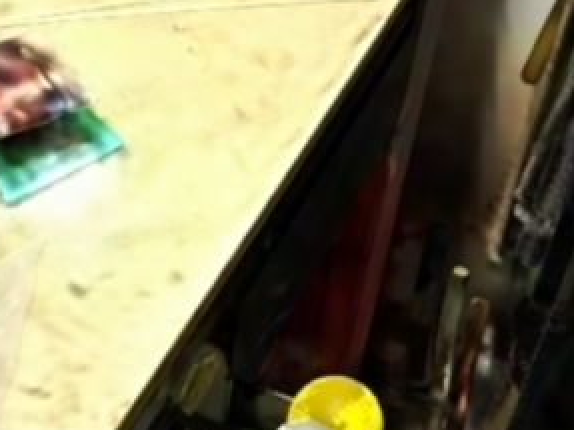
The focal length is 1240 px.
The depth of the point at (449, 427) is 161 centimeters.
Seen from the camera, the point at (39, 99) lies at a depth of 83 centimeters.
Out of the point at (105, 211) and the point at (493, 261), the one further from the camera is the point at (493, 261).
